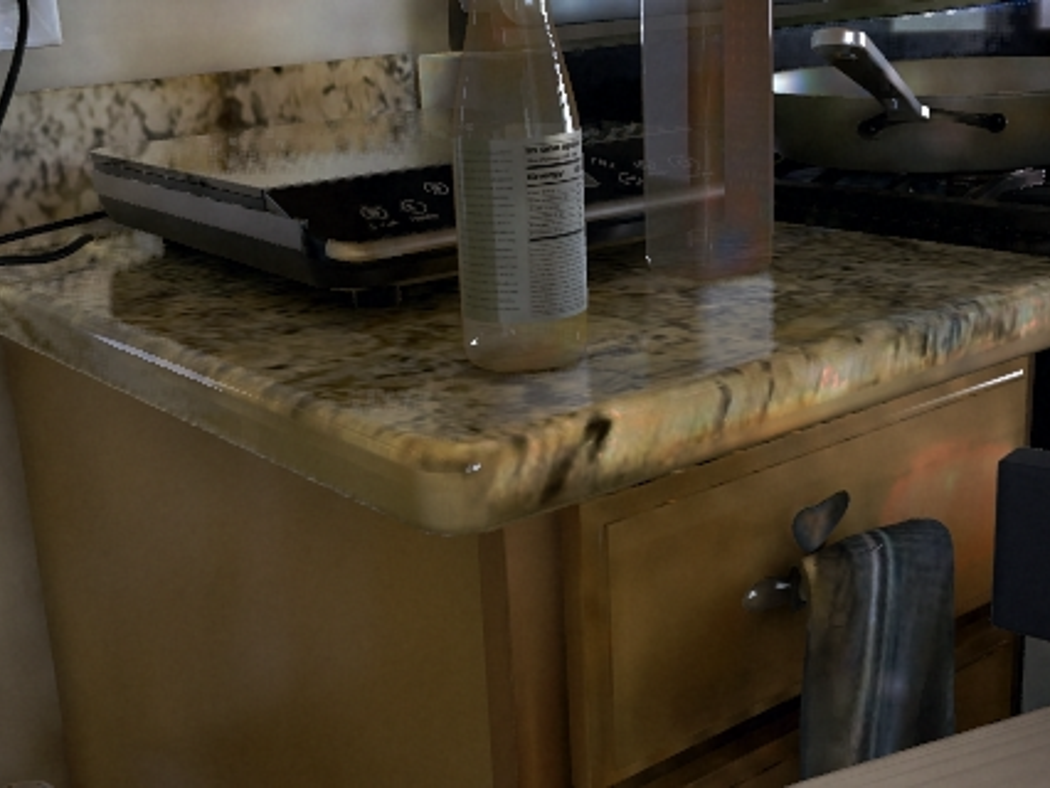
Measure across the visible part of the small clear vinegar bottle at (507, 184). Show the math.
Actual size ≈ 5.4 cm
Edges: (454, 187), (583, 181)
Size in the image = √((583 − 454)² + (187 − 181)²) = 129 px
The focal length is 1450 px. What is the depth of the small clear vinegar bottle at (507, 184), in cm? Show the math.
Distance from the camera = focal length × actual size ÷ size in the image = 1450 × 5.4 ÷ 129 = 60.7 cm
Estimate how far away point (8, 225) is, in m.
1.050
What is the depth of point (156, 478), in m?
0.895
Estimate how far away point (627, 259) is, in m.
0.836
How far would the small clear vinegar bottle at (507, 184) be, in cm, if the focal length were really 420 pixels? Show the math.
Distance from the camera = focal length × actual size ÷ size in the image = 420 × 5.4 ÷ 129 = 17.6 cm
